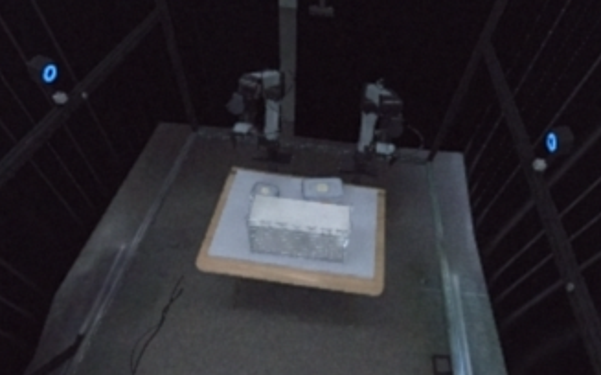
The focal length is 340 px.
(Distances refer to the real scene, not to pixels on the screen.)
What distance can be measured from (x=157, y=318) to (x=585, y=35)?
2.462 m

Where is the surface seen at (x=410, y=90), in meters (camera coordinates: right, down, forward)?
(0.781, -0.633, 2.407)

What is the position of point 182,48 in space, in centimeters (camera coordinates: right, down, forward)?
(-75.4, -88.2, 243.3)

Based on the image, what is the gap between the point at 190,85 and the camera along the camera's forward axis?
2.646 metres

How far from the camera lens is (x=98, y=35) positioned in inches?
84.22

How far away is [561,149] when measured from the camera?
113.2 centimetres

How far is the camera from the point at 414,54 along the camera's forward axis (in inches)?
86.84

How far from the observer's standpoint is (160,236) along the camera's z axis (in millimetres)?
2204

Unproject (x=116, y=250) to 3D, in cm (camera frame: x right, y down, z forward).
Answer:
(-109.5, 41.2, 212.6)

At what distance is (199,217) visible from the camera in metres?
2.308

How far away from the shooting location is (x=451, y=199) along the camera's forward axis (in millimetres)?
2475

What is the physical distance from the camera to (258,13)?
221.9 centimetres

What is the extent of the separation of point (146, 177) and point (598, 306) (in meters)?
2.625

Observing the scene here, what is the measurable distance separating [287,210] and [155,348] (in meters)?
1.081

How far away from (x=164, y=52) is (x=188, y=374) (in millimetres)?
2004

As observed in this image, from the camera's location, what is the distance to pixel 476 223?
2.179 meters

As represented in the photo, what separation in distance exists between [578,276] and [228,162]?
2.211 meters
